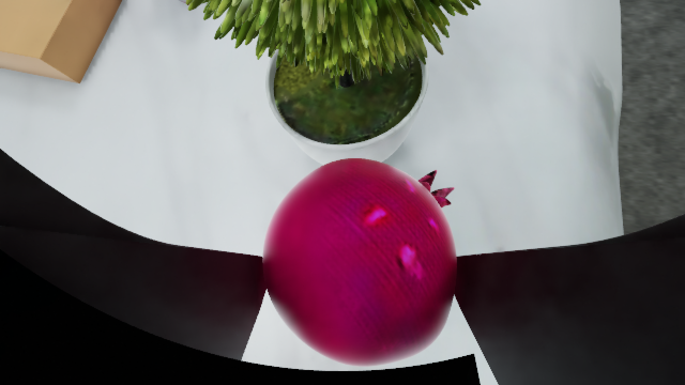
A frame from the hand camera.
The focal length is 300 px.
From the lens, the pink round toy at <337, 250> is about 0.086 m away.
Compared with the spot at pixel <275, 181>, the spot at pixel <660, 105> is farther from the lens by 0.699 m.
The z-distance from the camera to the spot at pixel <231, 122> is 0.272 m.
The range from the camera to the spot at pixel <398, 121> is 0.174 m.
